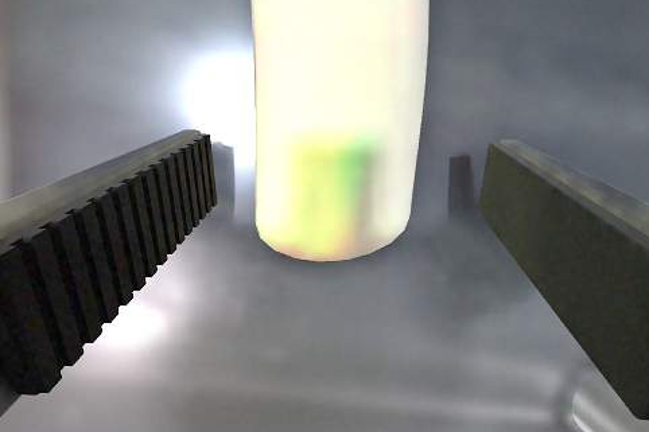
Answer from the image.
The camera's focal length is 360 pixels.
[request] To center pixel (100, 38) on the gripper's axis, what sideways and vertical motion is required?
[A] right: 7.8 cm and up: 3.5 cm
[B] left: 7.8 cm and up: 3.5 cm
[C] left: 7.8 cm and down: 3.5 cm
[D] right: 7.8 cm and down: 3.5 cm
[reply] [B] left: 7.8 cm and up: 3.5 cm
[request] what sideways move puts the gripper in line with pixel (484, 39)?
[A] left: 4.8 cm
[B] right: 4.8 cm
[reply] [B] right: 4.8 cm
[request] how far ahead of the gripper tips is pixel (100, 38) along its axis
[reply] 1.2 cm
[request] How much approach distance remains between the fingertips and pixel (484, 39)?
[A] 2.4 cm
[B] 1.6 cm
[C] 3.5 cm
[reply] [C] 3.5 cm
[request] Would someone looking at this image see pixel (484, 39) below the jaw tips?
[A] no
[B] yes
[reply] [A] no
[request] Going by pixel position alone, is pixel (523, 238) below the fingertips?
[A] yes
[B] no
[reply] [A] yes
